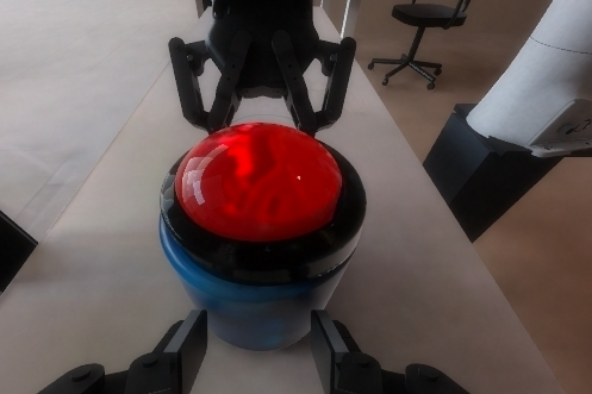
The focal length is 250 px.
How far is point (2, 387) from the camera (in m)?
0.15
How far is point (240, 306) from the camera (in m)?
0.11
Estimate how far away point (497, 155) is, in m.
0.45
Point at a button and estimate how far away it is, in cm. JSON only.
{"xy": [272, 237], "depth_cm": 9.8}
